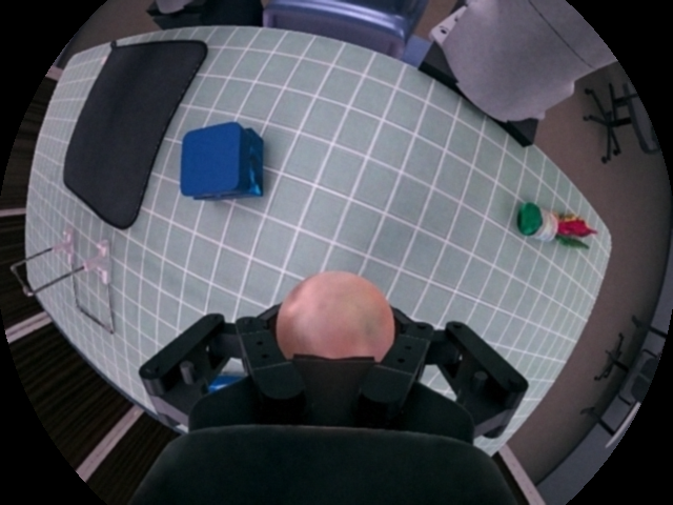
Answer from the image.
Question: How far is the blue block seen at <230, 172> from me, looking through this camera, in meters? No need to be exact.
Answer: Approx. 0.17m

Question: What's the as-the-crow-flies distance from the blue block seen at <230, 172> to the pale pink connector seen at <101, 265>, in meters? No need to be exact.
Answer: Approx. 0.28m

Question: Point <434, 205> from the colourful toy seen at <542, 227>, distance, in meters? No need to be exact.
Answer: Approx. 0.14m

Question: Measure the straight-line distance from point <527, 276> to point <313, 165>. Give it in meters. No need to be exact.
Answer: Approx. 0.31m

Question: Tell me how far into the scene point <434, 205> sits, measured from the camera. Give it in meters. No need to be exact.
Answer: Approx. 0.23m

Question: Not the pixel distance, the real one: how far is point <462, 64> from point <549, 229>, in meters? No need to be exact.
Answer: Approx. 0.21m

